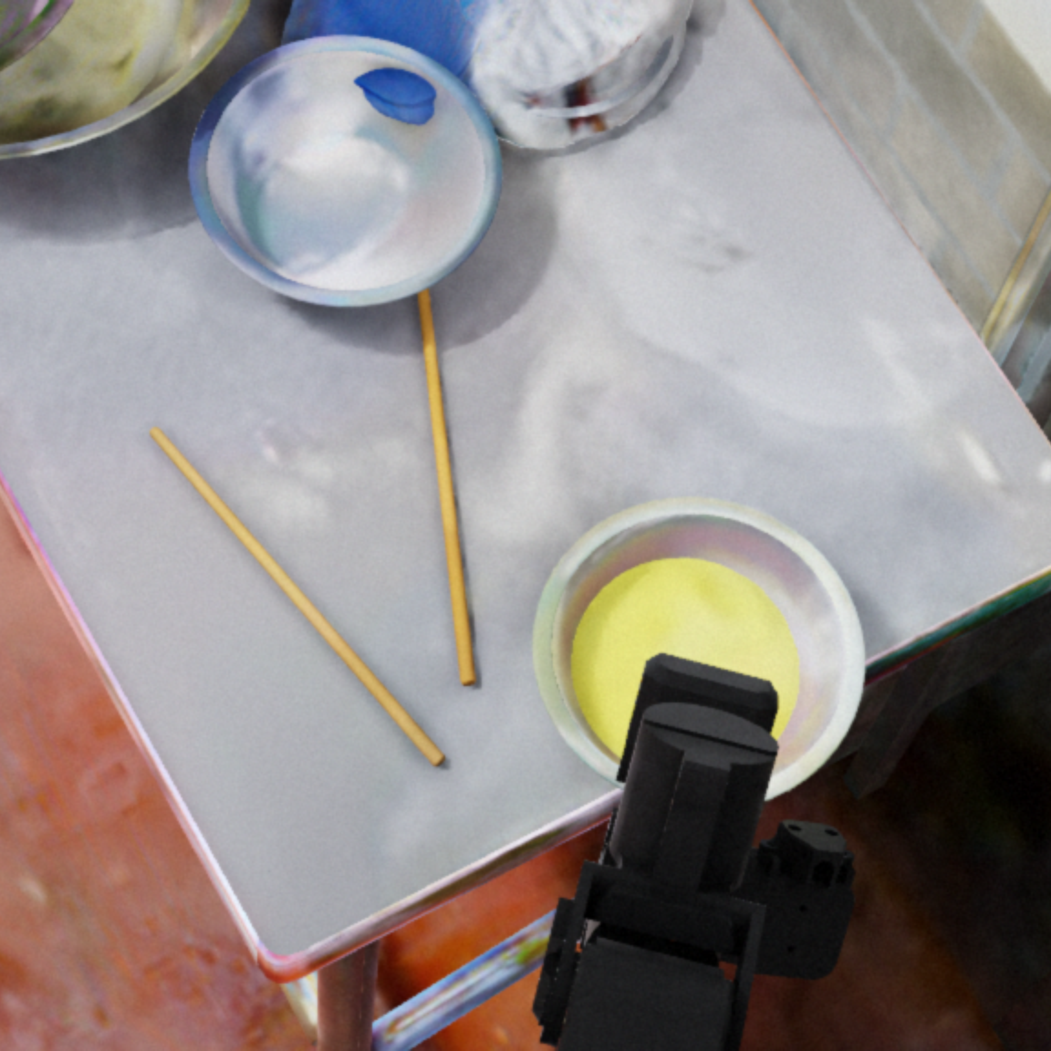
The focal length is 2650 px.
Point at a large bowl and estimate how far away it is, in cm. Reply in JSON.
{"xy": [194, 30], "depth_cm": 149.6}
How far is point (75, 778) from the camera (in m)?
2.18
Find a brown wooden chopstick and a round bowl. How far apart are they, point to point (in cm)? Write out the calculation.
Brown wooden chopstick: at (205, 491), depth ~ 141.4 cm
Round bowl: at (351, 218), depth ~ 149.2 cm
Offset in the image plane ~ 17.1 cm
Depth offset = 149.2 - 141.4 = 7.8 cm
Total distance = sqrt(offset in the image plane**2 + depth offset**2) = sqrt(17.1**2 + 7.8**2) = 18.8 cm
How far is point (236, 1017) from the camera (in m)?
2.11
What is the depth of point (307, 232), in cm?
148.6
